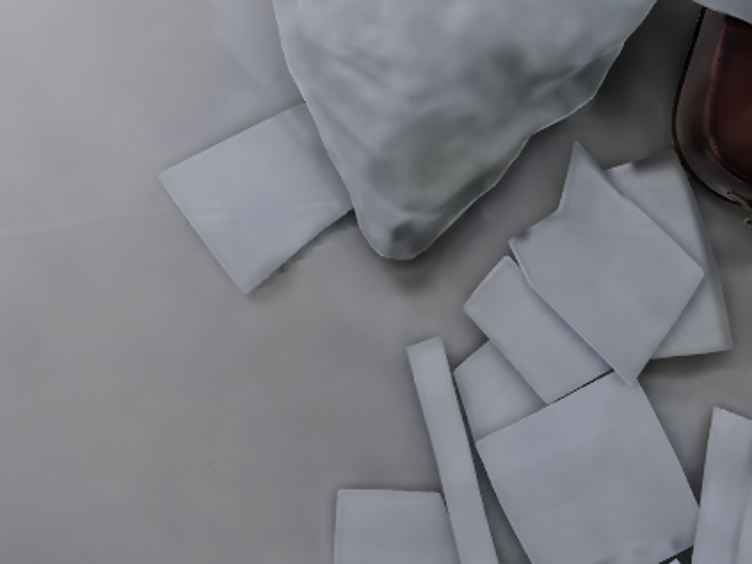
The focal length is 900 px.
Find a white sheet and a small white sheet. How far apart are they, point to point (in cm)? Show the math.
White sheet: pixel (251, 177), depth ≈ 71.9 cm
Small white sheet: pixel (637, 282), depth ≈ 63.7 cm
Difference in the image plane ≈ 29.0 cm
Depth difference = 71.9 - 63.7 = 8.2 cm
Distance = √(difference in the image plane² + depth difference²) = √(29.0² + 8.2²) = 30.1 cm
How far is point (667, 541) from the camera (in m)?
0.621
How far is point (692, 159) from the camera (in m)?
0.633
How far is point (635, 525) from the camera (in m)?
0.624
